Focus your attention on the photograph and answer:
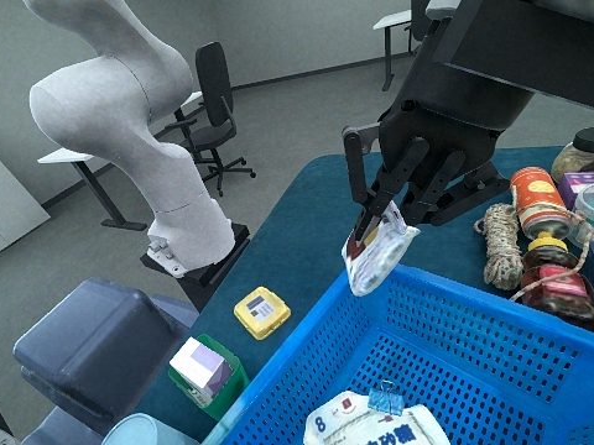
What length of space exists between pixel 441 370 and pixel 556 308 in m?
0.142

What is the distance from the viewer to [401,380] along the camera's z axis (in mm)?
361

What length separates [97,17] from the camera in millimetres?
337

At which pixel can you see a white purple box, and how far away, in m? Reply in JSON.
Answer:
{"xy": [197, 359], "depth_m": 0.329}

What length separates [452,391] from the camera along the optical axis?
34.1 centimetres

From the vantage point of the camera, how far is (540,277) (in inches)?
15.12

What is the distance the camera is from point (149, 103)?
40.4 centimetres

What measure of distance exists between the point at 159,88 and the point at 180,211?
0.205m

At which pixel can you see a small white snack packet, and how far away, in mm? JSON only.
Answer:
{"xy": [361, 273], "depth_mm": 244}

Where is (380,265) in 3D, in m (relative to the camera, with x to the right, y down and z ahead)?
(0.064, 0.034, 0.231)

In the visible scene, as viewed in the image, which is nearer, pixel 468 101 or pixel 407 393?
pixel 468 101

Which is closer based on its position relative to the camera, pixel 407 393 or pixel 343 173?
pixel 407 393

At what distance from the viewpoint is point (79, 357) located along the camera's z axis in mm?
448

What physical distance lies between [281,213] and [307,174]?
0.183 meters

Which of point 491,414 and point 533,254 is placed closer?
point 491,414

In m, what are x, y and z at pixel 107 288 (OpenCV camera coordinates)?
(-0.415, 0.144, 0.566)

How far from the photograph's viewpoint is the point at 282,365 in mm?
293

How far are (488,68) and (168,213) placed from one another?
48.3 cm

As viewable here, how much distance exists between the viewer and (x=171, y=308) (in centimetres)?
97.3
